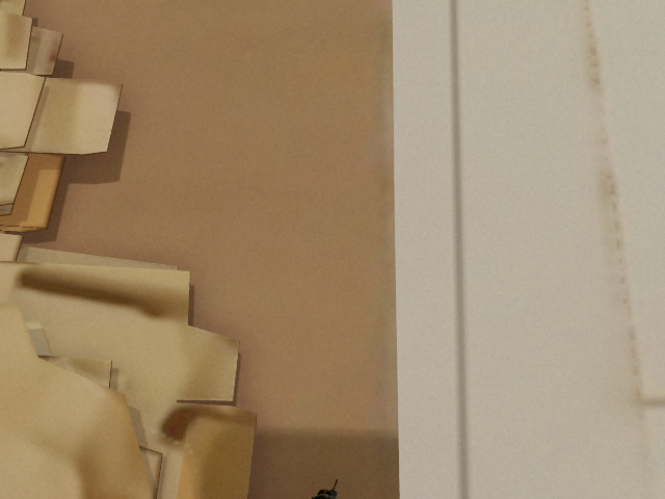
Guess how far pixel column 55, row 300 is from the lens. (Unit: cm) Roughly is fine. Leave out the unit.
13
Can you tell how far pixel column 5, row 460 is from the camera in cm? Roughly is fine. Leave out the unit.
10
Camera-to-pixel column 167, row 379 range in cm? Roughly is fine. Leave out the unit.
12
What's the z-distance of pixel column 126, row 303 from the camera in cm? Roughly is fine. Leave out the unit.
13
